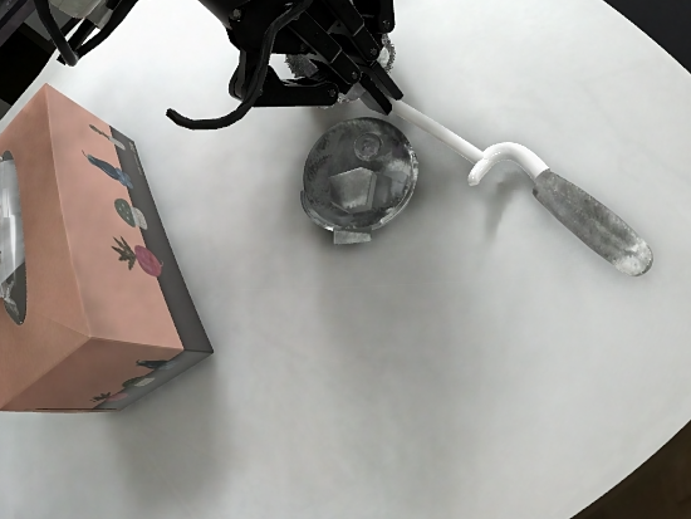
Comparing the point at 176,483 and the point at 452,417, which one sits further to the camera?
the point at 176,483

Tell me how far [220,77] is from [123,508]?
40.4cm

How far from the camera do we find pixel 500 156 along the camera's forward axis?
25.6 cm

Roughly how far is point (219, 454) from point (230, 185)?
210 mm

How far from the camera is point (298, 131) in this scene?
1.087ft

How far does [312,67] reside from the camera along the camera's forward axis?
0.286 m

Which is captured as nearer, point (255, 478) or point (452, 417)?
point (452, 417)

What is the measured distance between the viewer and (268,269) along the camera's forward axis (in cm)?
31.1

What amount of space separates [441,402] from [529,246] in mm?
111

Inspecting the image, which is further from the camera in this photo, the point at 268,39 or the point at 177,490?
the point at 177,490

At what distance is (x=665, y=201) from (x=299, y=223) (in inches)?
10.27

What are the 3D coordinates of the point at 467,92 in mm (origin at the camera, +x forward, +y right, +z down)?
(296, 93, -121)

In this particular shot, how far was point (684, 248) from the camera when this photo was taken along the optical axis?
0.745ft

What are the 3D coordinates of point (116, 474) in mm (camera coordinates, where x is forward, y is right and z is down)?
(308, -192, 191)

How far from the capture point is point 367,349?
0.277 m

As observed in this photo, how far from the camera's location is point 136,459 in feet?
1.005

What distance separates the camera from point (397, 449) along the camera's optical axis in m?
0.256
